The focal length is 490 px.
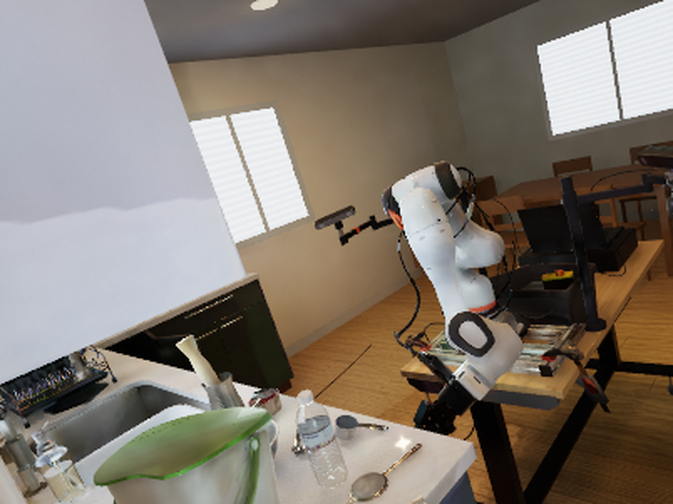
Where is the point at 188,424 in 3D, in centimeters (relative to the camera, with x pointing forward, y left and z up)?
(91.3, 25.3, -31.4)

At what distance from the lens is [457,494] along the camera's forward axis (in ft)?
3.04

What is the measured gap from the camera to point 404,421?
274.7 cm

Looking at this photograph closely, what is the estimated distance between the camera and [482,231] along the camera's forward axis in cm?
143.7

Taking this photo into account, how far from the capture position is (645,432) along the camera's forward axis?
78.05 inches

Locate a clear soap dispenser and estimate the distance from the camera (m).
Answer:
[52, 456], 1.233 m

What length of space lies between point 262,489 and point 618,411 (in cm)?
203.5

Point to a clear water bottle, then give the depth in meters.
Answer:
(327,473), 0.937 meters

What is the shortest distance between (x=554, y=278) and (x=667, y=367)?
3.522ft

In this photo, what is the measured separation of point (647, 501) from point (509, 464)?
0.64m

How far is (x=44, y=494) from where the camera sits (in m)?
1.34

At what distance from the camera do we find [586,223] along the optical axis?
1898 millimetres

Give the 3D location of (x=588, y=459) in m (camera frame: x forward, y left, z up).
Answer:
(1.957, -1.107, -0.910)

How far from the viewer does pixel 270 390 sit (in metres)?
1.36

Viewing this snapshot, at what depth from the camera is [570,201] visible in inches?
56.07
